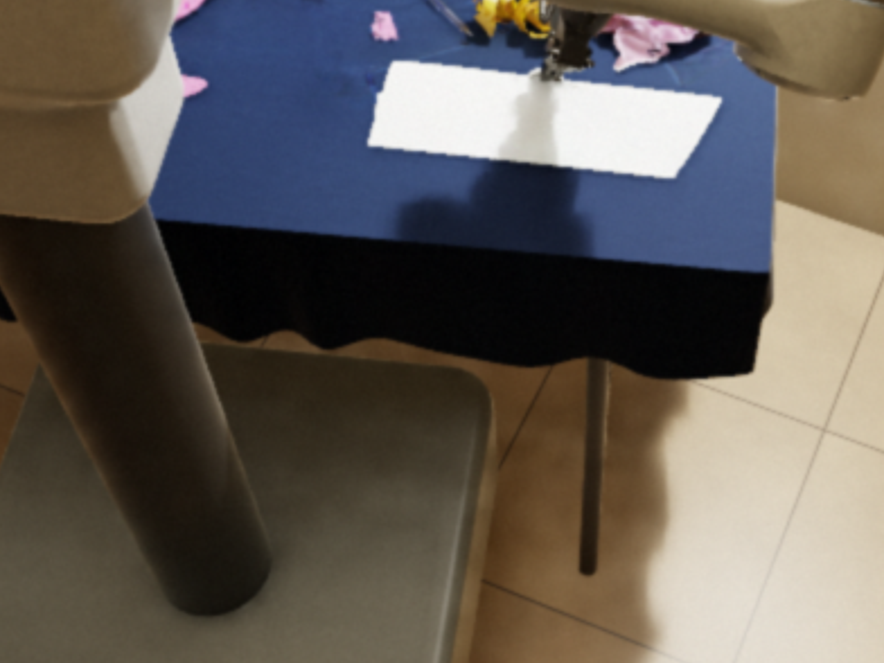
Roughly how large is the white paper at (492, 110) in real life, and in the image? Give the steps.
Physical size ≈ 32.0 cm
Edge pixels: (376, 98), (703, 133)
Apparent size = sqrt((703 - 376)^2 + (133 - 98)^2) = 329 px
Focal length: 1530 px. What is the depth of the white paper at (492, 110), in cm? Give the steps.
Distance = focal length * physical size / apparent size = 1530 * 32.0 / 329 = 148.8 cm
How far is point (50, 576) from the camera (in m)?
1.722
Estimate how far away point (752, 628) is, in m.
2.010
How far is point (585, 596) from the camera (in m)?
2.023
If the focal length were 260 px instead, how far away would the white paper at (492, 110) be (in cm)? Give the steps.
Distance = focal length * physical size / apparent size = 260 * 32.0 / 329 = 25.3 cm
